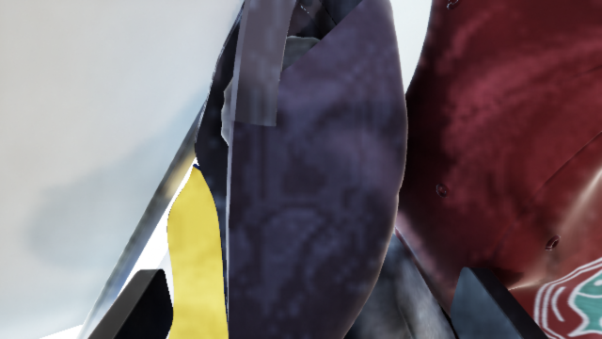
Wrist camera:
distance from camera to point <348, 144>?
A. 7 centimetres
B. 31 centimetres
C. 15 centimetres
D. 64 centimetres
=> A
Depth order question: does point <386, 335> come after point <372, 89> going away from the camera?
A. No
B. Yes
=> B
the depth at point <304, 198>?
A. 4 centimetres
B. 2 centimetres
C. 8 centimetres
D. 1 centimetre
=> C
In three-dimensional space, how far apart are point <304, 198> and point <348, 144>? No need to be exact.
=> 2 centimetres
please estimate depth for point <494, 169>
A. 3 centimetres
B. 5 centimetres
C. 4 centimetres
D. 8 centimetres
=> D
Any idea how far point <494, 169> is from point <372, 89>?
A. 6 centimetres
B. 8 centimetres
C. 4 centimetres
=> C
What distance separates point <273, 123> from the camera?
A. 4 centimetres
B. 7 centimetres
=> B
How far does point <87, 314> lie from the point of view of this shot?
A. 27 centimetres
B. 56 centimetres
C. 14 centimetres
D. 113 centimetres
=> A
